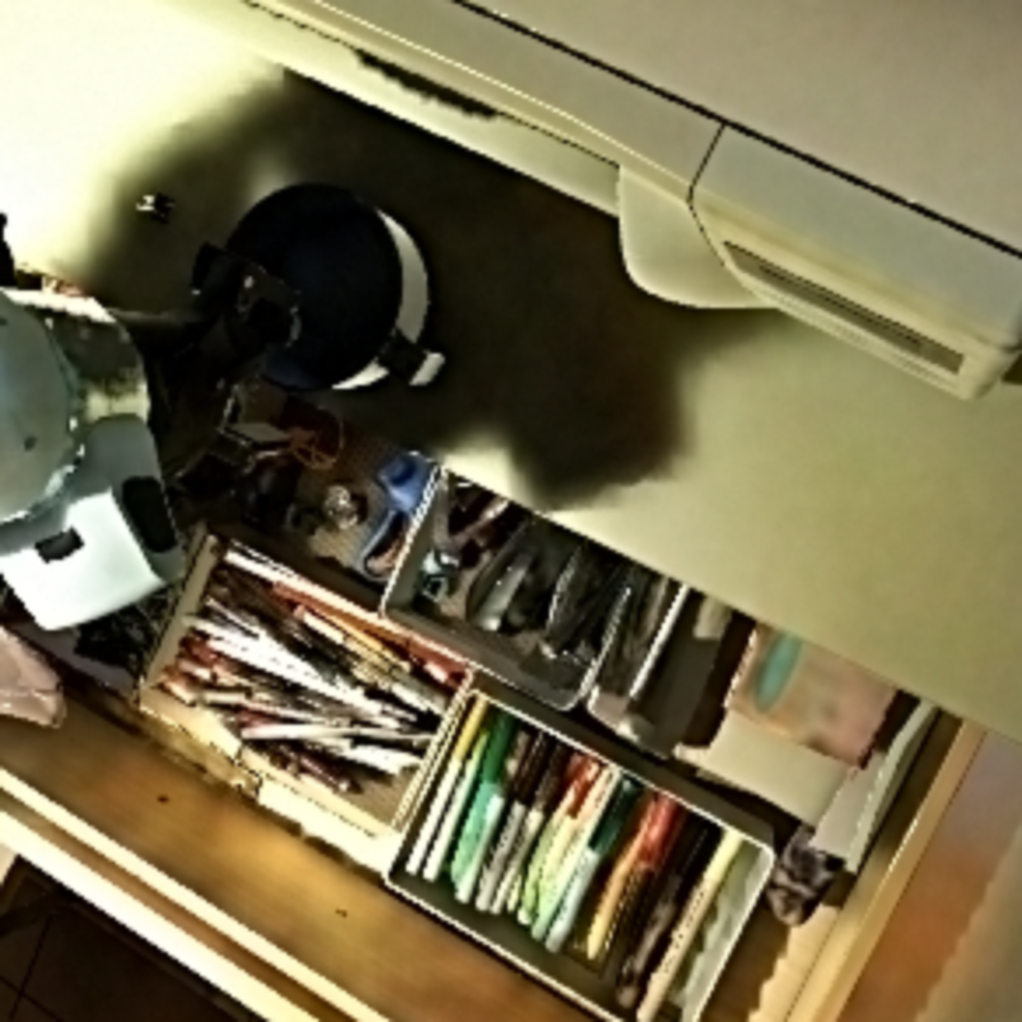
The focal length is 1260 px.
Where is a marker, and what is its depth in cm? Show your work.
Position in the image: (617, 950)
Edges: (604, 983), (671, 798)
Apparent size = √((671 − 604)² + (983 − 798)²) = 197 px
Real size ≈ 13.2 cm
Depth = focal length × real size ÷ apparent size = 1260 × 13.2 ÷ 197 = 84.4 cm
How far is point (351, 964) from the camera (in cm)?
82.3
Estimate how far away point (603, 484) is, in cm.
65.5
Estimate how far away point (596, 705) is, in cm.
80.1
